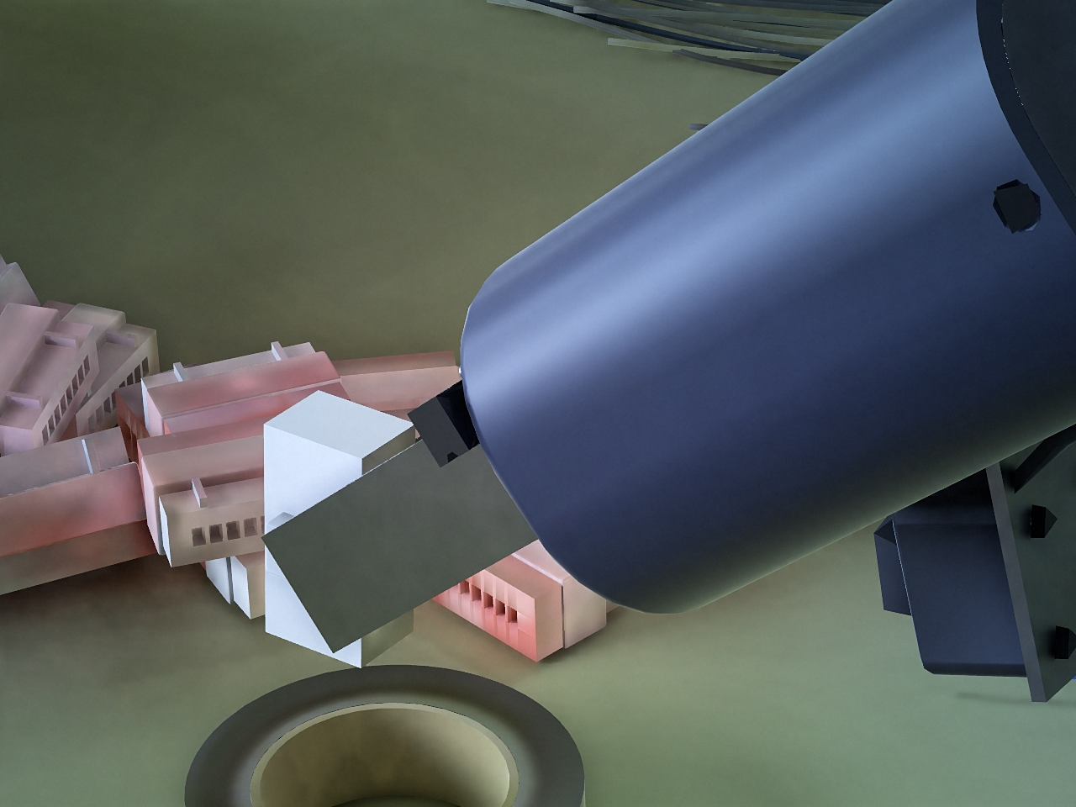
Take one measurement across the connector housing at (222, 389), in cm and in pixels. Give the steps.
Real size ≈ 3.2 cm
Edge pixels: (143, 406), (334, 366)
Size in the image = √((334 − 143)² + (406 − 366)²) = 195 px
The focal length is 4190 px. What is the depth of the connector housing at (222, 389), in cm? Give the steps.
Distance = focal length × real size ÷ size in the image = 4190 × 3.2 ÷ 195 = 68.8 cm
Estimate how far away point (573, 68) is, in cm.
83.5
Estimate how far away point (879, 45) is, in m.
0.422
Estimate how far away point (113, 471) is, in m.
0.681
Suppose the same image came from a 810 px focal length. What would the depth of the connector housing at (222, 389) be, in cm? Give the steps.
Distance = focal length × real size ÷ size in the image = 810 × 3.2 ÷ 195 = 13.3 cm
